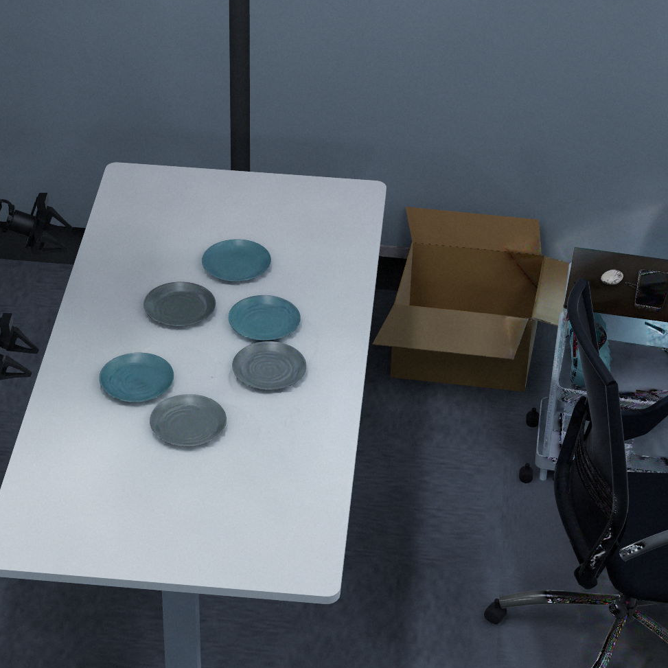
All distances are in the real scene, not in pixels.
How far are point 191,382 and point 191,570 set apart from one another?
0.631m

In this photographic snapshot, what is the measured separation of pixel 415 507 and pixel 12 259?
5.670 feet

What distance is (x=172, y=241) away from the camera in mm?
4992

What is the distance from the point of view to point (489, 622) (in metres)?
4.968

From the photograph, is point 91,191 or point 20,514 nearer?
point 20,514

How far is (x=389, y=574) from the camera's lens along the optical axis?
5.095 meters

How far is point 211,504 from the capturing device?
4214 mm

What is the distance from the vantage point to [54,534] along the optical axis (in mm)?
4126

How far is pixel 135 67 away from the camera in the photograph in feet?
18.310

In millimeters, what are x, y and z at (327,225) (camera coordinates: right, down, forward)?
(-19, -297, 5067)

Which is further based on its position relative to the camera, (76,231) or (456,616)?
(76,231)

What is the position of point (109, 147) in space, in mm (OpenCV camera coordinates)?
(-700, -583, 5772)

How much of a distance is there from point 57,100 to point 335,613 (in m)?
1.839

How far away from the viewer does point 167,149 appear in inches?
226.60

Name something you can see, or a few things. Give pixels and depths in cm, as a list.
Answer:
- grey plate (191, 419): 443.1 cm
- phone (655, 294): 501.5 cm
- teal plate (128, 383): 452.6 cm
- office chair (642, 507): 467.9 cm

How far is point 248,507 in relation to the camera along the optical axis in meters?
4.208

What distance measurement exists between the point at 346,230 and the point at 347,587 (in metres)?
0.975

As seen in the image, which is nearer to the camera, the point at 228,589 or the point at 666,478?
the point at 228,589
